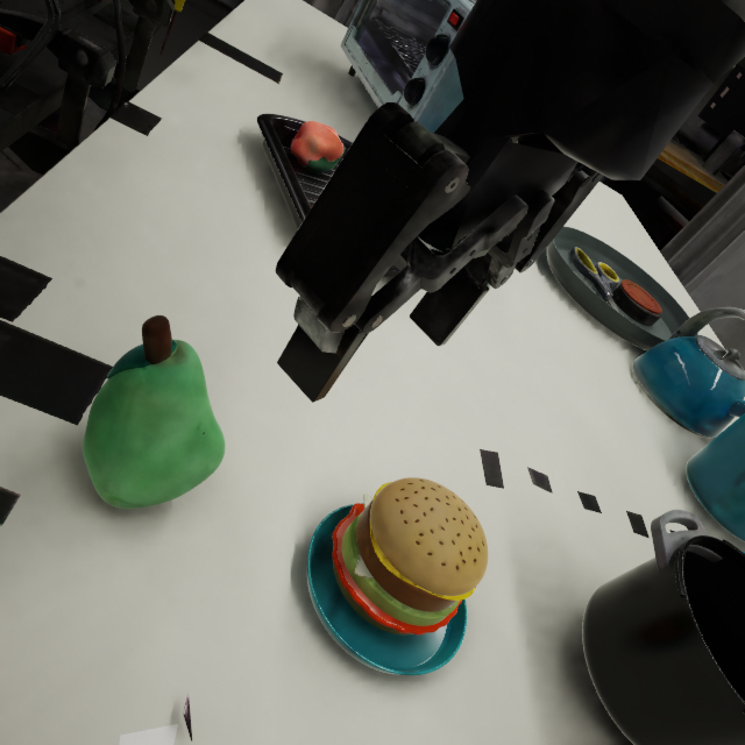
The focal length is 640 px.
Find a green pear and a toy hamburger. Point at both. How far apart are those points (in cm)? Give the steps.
Green pear: pixel (162, 434), depth ≈ 28.5 cm
Toy hamburger: pixel (437, 547), depth ≈ 30.8 cm
Offset across the image ≈ 13.8 cm
Depth offset = 30.8 − 28.5 = 2.3 cm
Total distance = √(offset across the image² + depth offset²) = √(13.8² + 2.3²) = 14.0 cm
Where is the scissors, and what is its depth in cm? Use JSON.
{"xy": [602, 272], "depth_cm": 93.3}
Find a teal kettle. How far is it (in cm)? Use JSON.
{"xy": [665, 373], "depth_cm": 71.7}
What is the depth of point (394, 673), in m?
0.31
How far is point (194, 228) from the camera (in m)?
0.51
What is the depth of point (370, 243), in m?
0.17
